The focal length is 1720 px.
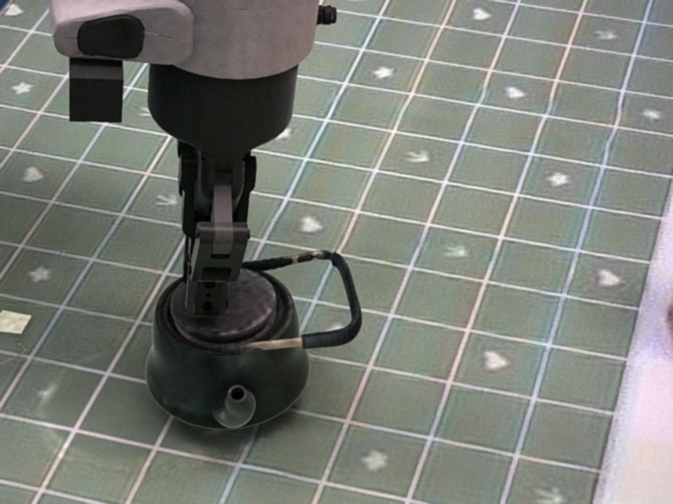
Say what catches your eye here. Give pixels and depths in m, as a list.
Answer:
- black teapot (268,364): 0.957 m
- tea bag tag (9,325): 1.058 m

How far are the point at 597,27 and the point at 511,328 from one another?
363 mm

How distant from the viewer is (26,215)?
1.147 m

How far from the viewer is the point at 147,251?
1.117 m

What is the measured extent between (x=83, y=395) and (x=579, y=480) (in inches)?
11.51

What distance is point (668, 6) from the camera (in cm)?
135.3

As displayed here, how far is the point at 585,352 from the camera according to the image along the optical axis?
1040mm

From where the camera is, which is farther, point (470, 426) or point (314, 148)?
point (314, 148)

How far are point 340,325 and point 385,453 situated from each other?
0.113 meters

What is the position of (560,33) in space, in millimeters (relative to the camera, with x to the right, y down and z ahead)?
(172, -168, 1322)

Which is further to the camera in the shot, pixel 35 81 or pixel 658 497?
pixel 35 81

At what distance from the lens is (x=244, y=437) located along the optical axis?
98.4cm

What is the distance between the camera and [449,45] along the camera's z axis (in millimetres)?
1309

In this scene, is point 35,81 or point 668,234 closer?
point 668,234

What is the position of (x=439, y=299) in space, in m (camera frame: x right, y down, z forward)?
(0.065, 0.030, 1.078)

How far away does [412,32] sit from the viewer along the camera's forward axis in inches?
52.12

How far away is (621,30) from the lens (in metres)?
1.326

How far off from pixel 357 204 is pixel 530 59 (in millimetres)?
223
